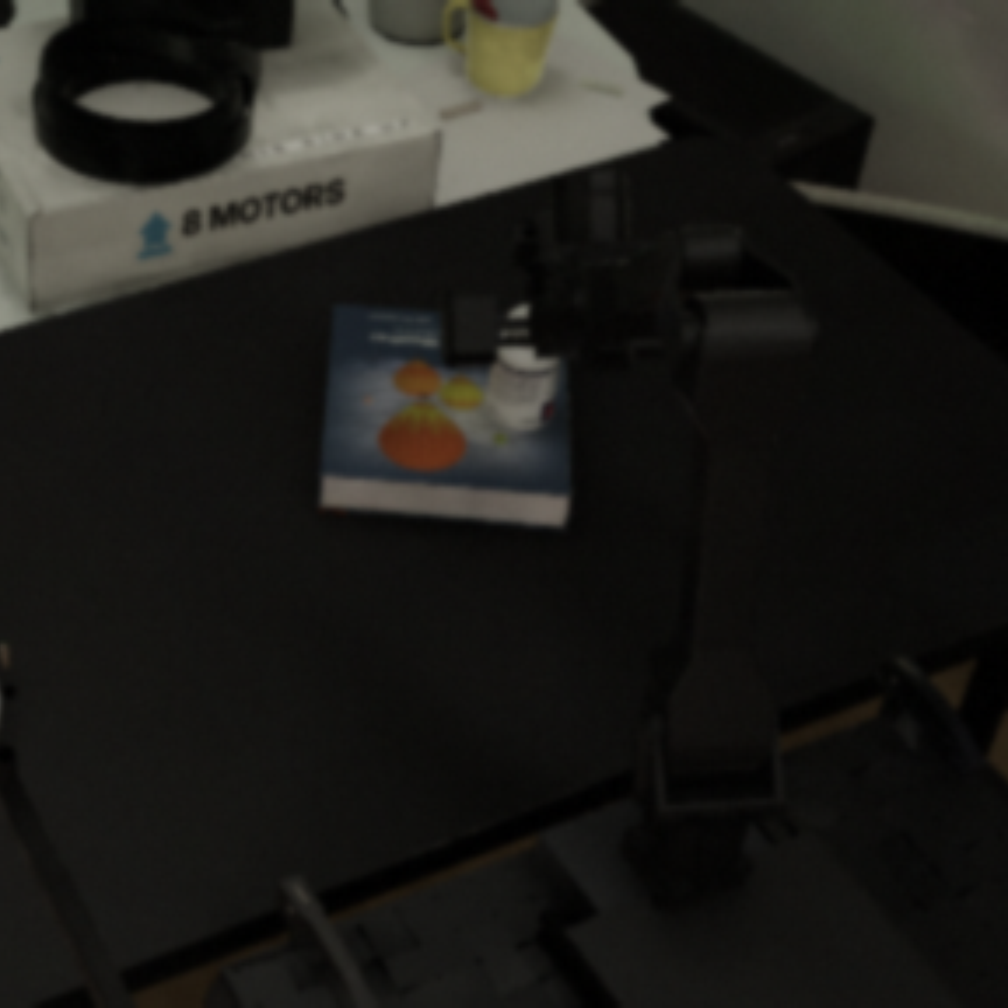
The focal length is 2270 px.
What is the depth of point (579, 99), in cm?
244.7
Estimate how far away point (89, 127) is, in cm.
208.1
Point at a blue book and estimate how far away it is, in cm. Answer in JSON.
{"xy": [393, 397], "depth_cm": 195.7}
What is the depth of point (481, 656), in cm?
179.2
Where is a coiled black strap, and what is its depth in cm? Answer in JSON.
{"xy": [152, 40], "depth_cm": 211.2}
